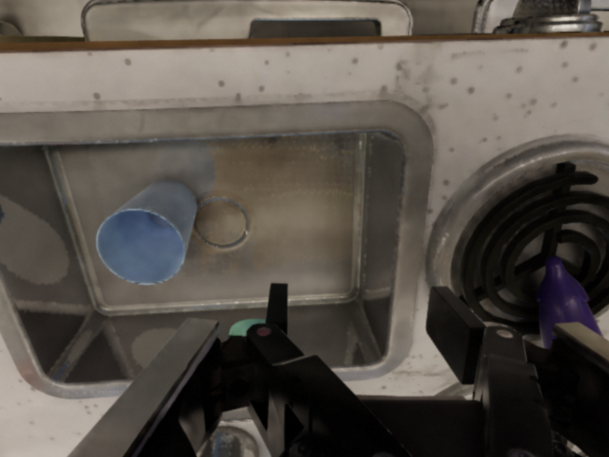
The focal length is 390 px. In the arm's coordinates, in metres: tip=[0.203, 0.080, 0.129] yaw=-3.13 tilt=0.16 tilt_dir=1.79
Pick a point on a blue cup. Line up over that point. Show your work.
Blue cup: pixel (155, 218)
Going straight down, the gripper lands at: (325, 192)
Offset right in the image: about -0.122 m
Offset up in the image: about -0.022 m
Image right, in the arm's axes = (cos(yaw), sin(yaw)) = (cos(-3.13), sin(-3.13)) = (-1.000, -0.012)
Image up, in the arm's axes = (-sin(yaw), cos(yaw)) = (0.012, -1.000)
Move = offset right * image right + offset up * image up = -0.122 * (-1.000, -0.012) + (-0.022) * (0.012, -1.000) = (0.122, 0.023) m
Target = tip + move = (0.203, 0.080) + (0.122, 0.023) = (0.325, 0.103) m
Distance to move = sqrt(0.122^2 + 0.023^2) = 0.124 m
Lined up before the move (within 0.02 m)? 0.124 >= 0.02, so no
